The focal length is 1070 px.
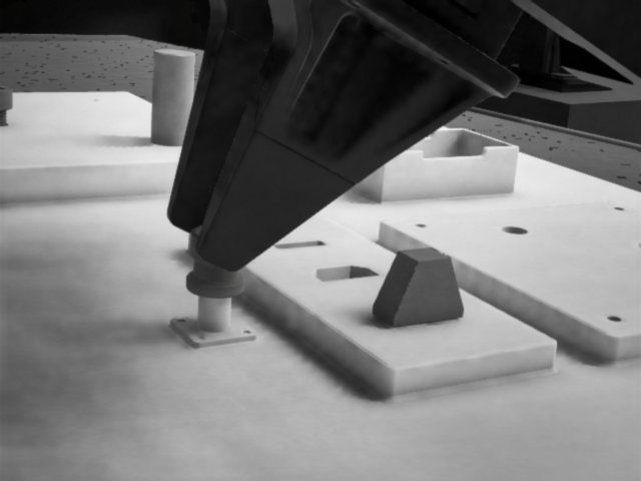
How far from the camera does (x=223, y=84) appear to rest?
0.888ft

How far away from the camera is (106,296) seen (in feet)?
0.963

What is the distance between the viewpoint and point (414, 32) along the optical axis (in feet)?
0.706

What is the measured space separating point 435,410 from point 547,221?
152 mm

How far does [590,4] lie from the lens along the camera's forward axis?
0.578 feet

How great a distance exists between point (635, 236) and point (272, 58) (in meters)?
0.179

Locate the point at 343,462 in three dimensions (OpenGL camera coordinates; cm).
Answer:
(0.4, -4.4, -21.3)

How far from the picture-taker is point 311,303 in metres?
0.277

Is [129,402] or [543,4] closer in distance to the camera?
[543,4]

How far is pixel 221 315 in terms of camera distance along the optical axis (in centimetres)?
26.8

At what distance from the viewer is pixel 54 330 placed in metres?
0.267

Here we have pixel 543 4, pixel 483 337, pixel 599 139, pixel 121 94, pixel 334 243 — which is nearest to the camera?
pixel 543 4

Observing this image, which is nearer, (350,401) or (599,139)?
(350,401)

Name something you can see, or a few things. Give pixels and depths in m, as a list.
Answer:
- dark grey tapered block (412, 290): 0.263 m
- grey peg (165, 88): 0.415 m

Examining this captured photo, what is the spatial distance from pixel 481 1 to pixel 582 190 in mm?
259

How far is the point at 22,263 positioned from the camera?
0.315 m

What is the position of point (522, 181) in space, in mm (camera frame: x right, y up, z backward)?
(88, 26, -471)

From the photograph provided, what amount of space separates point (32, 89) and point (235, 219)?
438 mm
